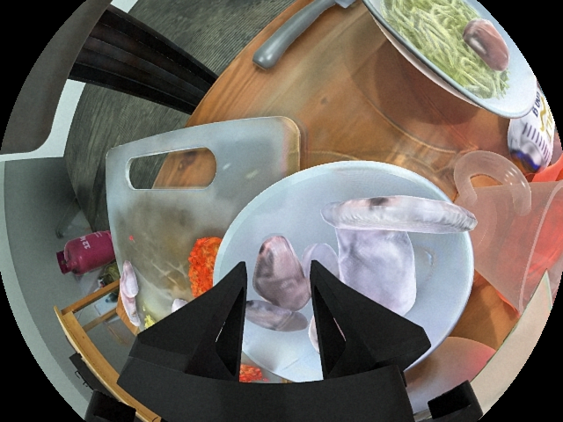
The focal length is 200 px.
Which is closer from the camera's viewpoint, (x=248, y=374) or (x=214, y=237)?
(x=214, y=237)

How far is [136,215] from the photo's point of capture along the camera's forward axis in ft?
0.597

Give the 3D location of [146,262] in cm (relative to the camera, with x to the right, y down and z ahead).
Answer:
(-15.9, 6.1, 19.1)

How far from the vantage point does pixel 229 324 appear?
0.086 meters

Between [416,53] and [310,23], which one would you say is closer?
[416,53]

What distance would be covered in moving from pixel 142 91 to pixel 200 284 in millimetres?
277

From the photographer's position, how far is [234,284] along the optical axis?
0.080 metres

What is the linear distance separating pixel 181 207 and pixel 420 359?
0.230 m

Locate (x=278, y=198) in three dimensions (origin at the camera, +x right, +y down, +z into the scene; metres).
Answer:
(-0.002, -0.006, 0.097)

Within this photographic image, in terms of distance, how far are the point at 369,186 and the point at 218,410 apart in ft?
0.354

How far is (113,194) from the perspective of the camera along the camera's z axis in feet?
0.625

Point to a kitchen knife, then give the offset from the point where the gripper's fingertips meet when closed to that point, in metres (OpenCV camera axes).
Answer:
(304,18), offset (0.021, -0.192, -0.005)

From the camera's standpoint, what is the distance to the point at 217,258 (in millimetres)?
105

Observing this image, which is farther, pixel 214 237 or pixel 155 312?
pixel 155 312

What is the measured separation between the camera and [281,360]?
0.398ft

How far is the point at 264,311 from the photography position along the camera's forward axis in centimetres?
12.0

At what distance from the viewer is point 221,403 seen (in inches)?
1.04

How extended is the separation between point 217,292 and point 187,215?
11.4cm

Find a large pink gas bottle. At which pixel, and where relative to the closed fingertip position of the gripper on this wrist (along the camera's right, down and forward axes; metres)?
(85,253), offset (-1.534, 0.301, 0.874)
